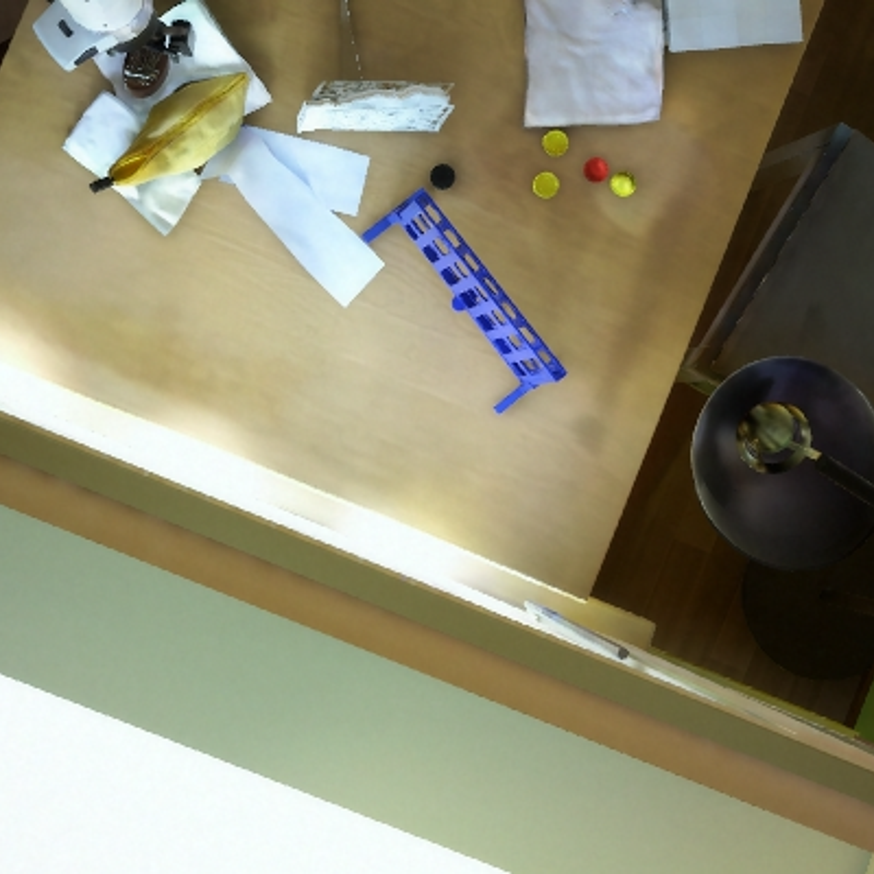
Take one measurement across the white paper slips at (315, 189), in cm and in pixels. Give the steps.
Physical size ≈ 14.0 cm
Edge pixels: (277, 233), (351, 150)
Size in the image = √((351 - 277)² + (233 - 150)²) = 111 px
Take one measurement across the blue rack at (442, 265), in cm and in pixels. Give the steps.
Physical size ≈ 27.5 cm
Edge pixels: (392, 209), (530, 390)
Size in the image = √((530 - 392)² + (390 - 209)²) = 228 px
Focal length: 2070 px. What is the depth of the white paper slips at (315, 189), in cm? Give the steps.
Distance = focal length · physical size / size in the image = 2070 · 14.0 / 111 = 261.1 cm
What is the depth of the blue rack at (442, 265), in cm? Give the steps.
Distance = focal length · physical size / size in the image = 2070 · 27.5 / 228 = 249.7 cm
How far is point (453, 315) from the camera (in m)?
2.558
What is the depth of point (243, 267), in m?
2.519
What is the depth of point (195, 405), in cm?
251.1
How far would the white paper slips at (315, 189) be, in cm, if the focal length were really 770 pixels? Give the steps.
Distance = focal length · physical size / size in the image = 770 · 14.0 / 111 = 97.1 cm
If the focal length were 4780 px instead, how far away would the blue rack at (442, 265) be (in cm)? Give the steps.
Distance = focal length · physical size / size in the image = 4780 · 27.5 / 228 = 576.5 cm
